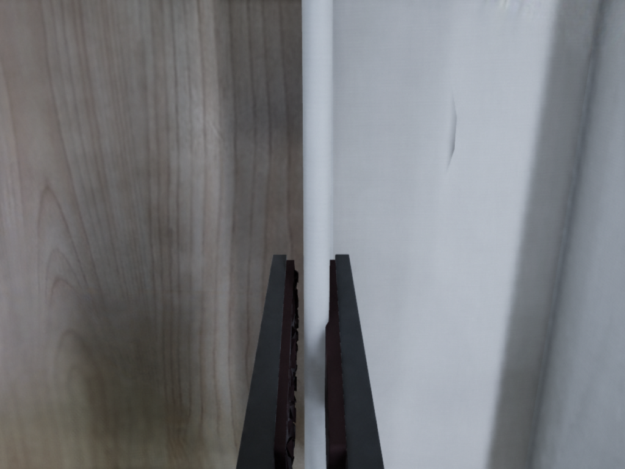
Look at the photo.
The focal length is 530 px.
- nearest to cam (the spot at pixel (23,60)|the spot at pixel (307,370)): The spot at pixel (307,370)
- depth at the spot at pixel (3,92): 22.9 cm
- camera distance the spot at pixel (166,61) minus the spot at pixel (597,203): 4.3 cm
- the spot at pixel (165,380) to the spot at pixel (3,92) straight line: 15.8 cm
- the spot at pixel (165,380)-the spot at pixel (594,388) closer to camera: The spot at pixel (594,388)
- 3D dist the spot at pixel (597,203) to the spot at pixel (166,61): 17.8 cm
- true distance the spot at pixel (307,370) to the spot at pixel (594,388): 12.2 cm
